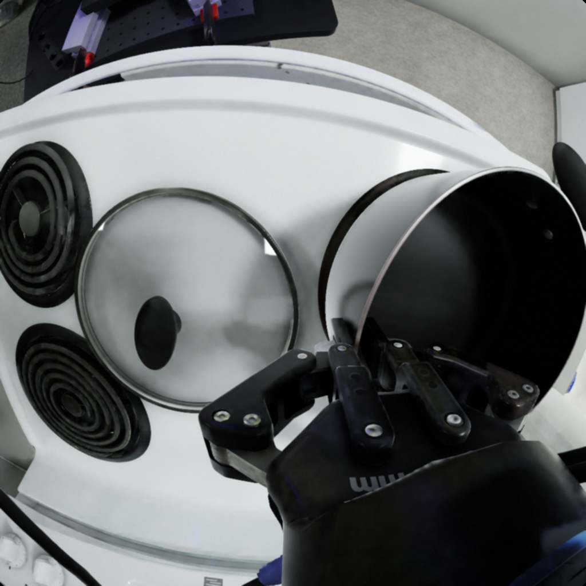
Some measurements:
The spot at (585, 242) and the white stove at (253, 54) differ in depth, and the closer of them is the spot at (585, 242).
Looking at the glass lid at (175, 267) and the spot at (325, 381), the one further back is the glass lid at (175, 267).
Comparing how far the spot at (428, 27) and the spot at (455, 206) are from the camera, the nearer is the spot at (455, 206).
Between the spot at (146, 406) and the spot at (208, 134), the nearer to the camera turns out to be the spot at (208, 134).
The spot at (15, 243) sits 8 inches from the camera.
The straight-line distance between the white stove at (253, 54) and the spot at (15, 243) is 13 inches.
